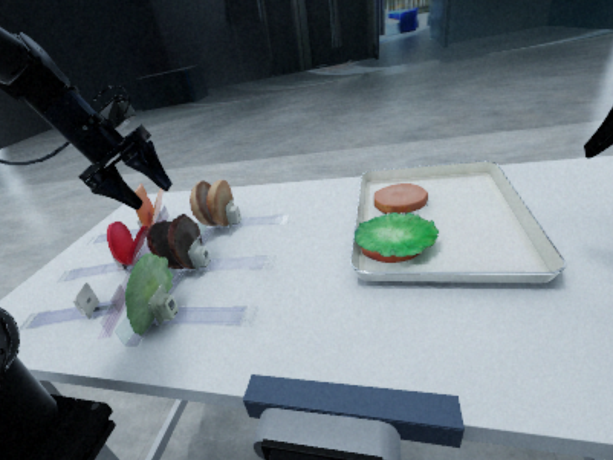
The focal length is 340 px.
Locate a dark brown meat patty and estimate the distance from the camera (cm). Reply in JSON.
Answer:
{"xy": [188, 228], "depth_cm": 55.8}

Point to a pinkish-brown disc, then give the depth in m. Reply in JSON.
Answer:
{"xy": [404, 193], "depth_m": 0.676}

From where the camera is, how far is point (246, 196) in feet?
2.708

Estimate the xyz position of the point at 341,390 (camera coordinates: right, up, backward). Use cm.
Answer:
(3.2, -16.7, -34.1)

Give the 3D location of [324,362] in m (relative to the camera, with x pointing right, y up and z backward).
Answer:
(0.016, -0.153, -0.377)

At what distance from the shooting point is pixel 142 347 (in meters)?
0.425

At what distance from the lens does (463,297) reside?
447 millimetres

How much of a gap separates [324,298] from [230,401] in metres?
0.184

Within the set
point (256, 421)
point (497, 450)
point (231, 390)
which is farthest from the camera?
point (256, 421)

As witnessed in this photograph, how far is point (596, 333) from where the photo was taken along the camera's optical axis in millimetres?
380

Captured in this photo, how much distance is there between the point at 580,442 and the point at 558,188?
0.480m

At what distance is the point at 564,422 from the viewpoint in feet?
0.991

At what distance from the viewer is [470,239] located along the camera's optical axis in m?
0.550

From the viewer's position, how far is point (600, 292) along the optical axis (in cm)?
43.0

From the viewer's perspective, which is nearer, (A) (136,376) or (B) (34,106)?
(A) (136,376)

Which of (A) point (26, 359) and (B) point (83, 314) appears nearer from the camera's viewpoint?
(A) point (26, 359)

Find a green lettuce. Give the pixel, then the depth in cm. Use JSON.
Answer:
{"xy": [382, 230], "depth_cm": 56.2}

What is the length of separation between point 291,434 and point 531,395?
250mm

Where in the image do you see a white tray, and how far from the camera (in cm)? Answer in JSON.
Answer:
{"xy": [471, 191], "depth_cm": 68.2}

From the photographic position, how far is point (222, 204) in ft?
2.195

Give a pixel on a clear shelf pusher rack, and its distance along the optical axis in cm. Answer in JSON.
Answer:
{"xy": [233, 317], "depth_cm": 45.3}

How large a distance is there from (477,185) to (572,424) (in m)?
0.476
